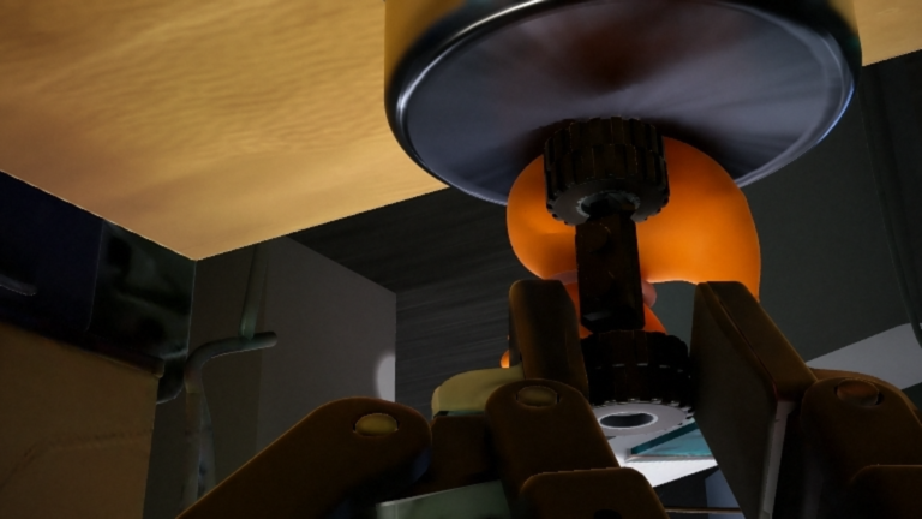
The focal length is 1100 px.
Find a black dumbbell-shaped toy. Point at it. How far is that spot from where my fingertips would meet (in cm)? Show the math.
Where the fingertips would meet: at (624, 338), depth ≈ 17.1 cm
Black dumbbell-shaped toy: at (594, 189), depth ≈ 17.9 cm
Ahead = object depth − fingertip depth = 17.9 − 17.1 = 0.8 cm
Right of the fingertips ≈ -0.4 cm
Down from the fingertips ≈ -2.4 cm
Total distance = √(ahead² + right² + down²) = √(0.8² + (-0.4)² + (-2.4)²) = 2.6 cm
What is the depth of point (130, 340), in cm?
168.2
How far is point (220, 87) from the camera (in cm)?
41.1
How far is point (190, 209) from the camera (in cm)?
50.6
